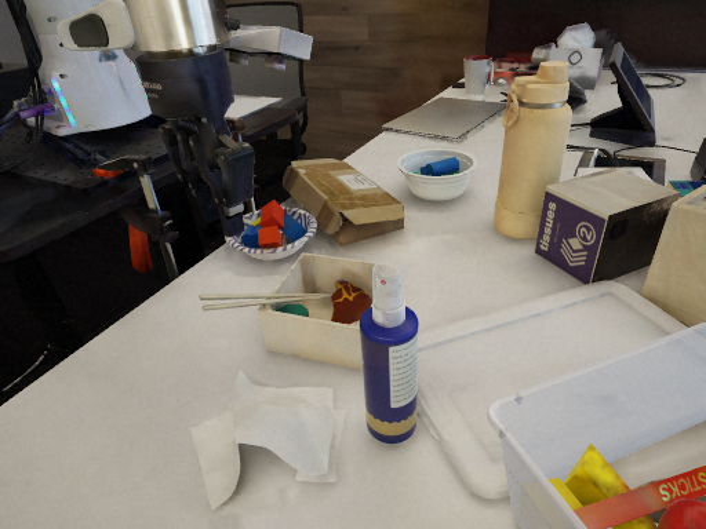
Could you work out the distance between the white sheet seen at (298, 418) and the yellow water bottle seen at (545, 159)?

50.6 cm

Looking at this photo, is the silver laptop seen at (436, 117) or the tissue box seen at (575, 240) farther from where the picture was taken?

the silver laptop

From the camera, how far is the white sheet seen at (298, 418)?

44.0 cm

